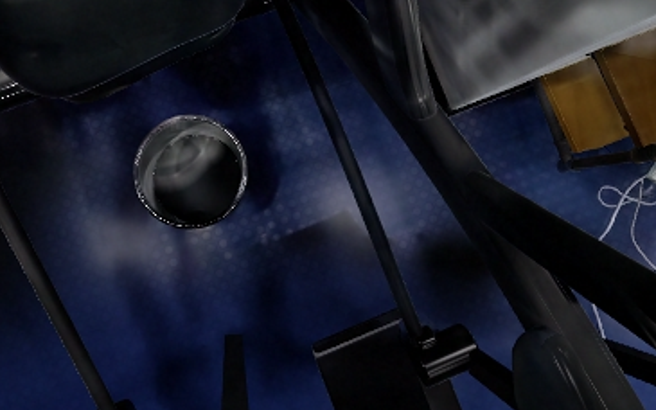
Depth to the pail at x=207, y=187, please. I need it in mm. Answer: about 1388 millimetres
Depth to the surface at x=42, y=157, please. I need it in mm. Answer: about 1321 millimetres
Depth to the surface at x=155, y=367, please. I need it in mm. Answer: about 1365 millimetres
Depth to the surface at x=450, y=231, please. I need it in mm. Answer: about 1502 millimetres
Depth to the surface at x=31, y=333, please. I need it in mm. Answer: about 1313 millimetres
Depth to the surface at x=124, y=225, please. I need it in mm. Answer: about 1355 millimetres
